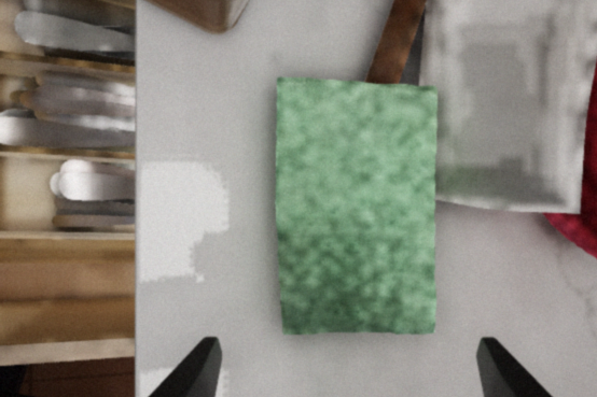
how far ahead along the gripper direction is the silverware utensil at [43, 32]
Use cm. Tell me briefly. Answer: 25.1cm along the approach axis.
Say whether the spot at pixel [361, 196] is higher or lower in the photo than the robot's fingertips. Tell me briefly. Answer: In the photo, the spot at pixel [361, 196] appears higher than the robot's fingertips.
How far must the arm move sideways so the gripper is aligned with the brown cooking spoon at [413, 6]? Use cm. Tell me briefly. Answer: Roughly 3.0cm right for the brown cooking spoon at [413, 6].
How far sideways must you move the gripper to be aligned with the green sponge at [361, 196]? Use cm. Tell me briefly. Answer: 0.6cm right, more or less.
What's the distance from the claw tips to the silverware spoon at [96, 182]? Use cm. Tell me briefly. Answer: The fingertips are 28.4cm from the silverware spoon at [96, 182].
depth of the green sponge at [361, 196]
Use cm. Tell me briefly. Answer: The green sponge at [361, 196] sits about 16.6cm away.
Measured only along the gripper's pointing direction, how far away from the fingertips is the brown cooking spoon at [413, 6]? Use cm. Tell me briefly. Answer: Close to 12.2cm.
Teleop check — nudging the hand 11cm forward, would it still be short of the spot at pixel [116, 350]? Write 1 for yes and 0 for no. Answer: 0
